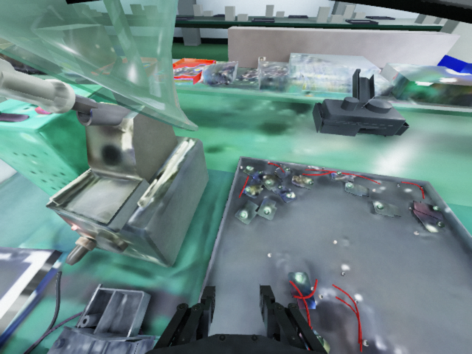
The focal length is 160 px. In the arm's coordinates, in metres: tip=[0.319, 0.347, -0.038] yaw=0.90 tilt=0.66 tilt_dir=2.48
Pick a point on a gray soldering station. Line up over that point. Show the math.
Gray soldering station: pixel (139, 175)
Where the gripper would land: (237, 300)
Error right in the image ≈ -0.096 m
Error up in the image ≈ 0.087 m
Image right, in the arm's axes = (cos(yaw), sin(yaw)) = (cos(0.90), sin(0.90)) = (0.622, 0.783)
Image up, in the arm's axes = (-sin(yaw), cos(yaw)) = (-0.783, 0.622)
Move = error right · image right + error up · image up = -0.096 · (0.622, 0.783) + 0.087 · (-0.783, 0.622) = (-0.128, -0.021) m
Target = tip + move = (0.319, 0.347) + (-0.128, -0.021) = (0.191, 0.326) m
Length of the move = √((-0.128)² + (-0.021)²) = 0.130 m
Lined up before the move (within 0.02 m)? 0.130 ≥ 0.02, so no
